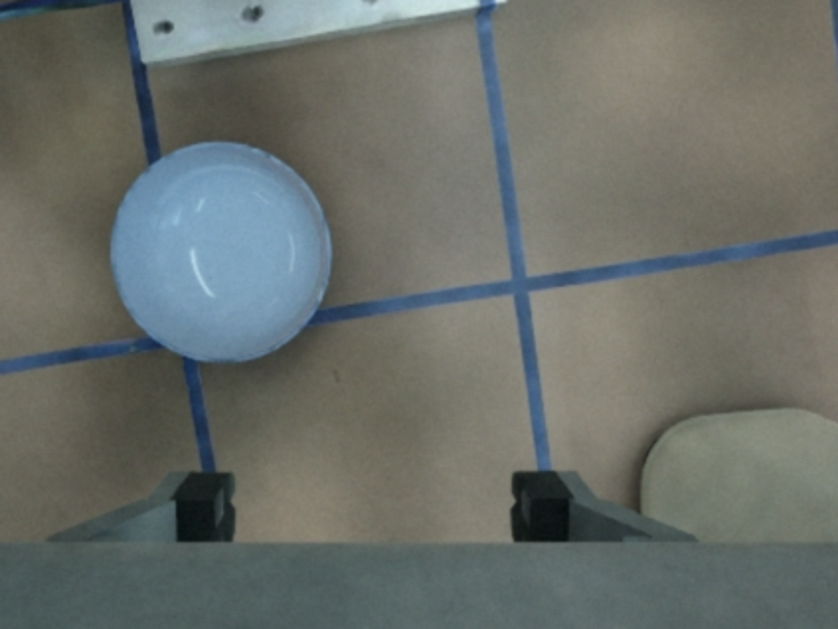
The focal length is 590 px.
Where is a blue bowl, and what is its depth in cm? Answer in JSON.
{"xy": [180, 262], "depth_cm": 40.4}
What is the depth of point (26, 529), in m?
0.428
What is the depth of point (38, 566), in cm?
8.3
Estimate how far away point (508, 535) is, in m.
0.427
